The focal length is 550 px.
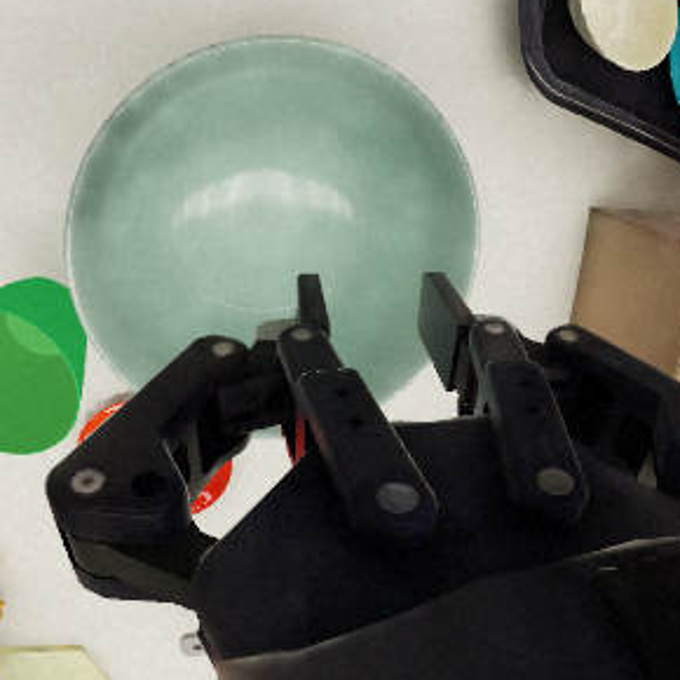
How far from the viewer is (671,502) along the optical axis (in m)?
0.082

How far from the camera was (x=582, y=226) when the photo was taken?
334 millimetres

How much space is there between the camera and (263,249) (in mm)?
280

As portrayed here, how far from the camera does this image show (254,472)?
0.356m

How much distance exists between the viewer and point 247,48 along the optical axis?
0.169 m

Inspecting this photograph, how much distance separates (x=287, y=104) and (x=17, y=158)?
0.147m

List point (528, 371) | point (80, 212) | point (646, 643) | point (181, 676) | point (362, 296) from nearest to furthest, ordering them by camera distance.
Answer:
point (646, 643) < point (528, 371) < point (80, 212) < point (362, 296) < point (181, 676)

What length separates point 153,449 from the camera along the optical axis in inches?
3.45

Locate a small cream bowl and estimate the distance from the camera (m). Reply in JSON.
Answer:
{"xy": [634, 3], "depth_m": 0.265}

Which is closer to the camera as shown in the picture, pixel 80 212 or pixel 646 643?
pixel 646 643

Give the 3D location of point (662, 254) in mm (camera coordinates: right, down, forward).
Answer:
(180, -39, 267)

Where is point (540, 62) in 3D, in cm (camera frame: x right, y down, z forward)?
(11.1, -14.1, 25.0)

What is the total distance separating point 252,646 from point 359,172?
0.235 metres

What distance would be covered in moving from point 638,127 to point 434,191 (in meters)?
0.165

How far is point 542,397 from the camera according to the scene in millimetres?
99

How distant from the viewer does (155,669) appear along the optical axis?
17.47 inches

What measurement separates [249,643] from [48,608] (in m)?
0.442

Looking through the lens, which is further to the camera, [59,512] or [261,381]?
[261,381]
